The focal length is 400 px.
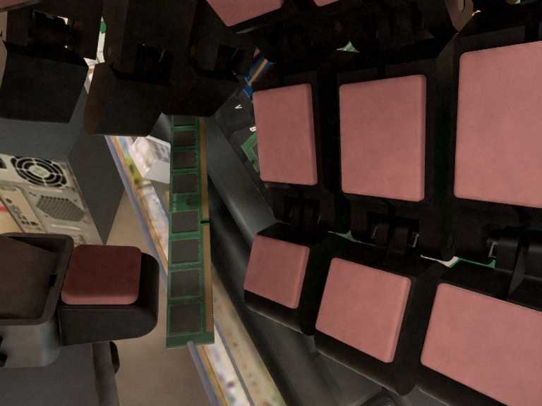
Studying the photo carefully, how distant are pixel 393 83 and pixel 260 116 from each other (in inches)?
1.85

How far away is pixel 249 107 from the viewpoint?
0.763ft

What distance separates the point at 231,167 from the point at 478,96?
0.14 metres

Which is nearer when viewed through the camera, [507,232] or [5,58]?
[507,232]

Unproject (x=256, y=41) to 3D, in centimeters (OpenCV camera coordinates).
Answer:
(-0.5, -5.2, 12.8)

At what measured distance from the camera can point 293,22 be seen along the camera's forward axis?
0.373 ft

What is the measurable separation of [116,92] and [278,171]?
79 millimetres

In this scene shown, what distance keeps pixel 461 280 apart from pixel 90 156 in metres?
0.84

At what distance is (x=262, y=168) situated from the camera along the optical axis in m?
0.13

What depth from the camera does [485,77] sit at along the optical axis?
7.5 centimetres

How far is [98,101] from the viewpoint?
16.7 centimetres

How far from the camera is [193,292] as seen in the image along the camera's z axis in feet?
0.53

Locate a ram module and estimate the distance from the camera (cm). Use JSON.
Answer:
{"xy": [195, 267], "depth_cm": 17.0}

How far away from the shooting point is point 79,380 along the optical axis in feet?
1.41

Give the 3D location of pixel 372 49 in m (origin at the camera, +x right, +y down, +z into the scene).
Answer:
(0.028, -0.043, 0.110)

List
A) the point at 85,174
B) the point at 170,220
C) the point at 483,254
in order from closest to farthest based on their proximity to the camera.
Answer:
1. the point at 483,254
2. the point at 170,220
3. the point at 85,174

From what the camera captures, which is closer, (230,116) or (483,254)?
(483,254)

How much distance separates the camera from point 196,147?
208mm
